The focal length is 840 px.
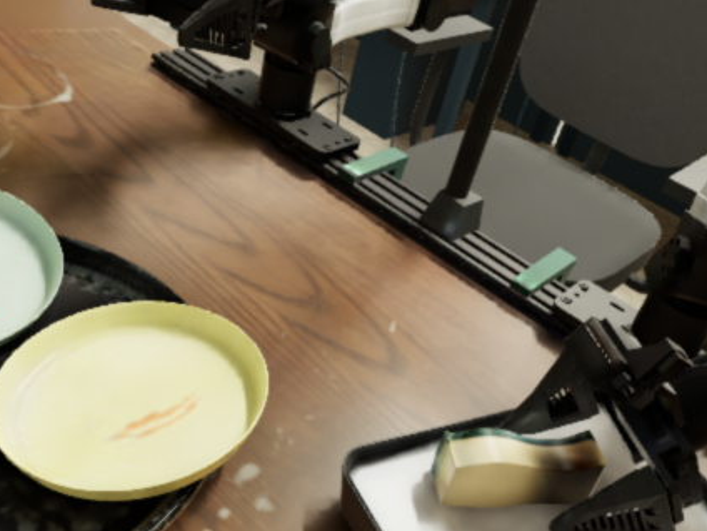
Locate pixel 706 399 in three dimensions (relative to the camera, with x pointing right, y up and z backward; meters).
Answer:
(0.227, -0.087, -0.537)

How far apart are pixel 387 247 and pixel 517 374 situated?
0.198 metres

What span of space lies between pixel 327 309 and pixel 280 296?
4.3 cm

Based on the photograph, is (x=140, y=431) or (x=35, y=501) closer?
(x=35, y=501)

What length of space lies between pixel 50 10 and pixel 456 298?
0.713 m

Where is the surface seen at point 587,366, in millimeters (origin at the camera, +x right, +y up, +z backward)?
(142, -61, -507)

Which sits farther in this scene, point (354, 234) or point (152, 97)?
point (152, 97)

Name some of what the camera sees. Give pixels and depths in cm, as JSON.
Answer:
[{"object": "tan sponge", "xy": [557, 476], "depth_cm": 56.2}, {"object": "yellow plate", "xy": [172, 413], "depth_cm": 57.8}]

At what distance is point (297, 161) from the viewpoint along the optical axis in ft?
3.124

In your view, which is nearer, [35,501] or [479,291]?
[35,501]

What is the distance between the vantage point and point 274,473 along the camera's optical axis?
1.917ft

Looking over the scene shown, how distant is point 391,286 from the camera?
802mm

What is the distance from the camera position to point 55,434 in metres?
0.556

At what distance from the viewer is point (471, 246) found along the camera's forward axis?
86.1 centimetres

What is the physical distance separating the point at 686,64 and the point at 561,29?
0.263 metres

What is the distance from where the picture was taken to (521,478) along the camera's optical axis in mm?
557

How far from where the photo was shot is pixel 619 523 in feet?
1.780

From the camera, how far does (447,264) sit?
2.811ft
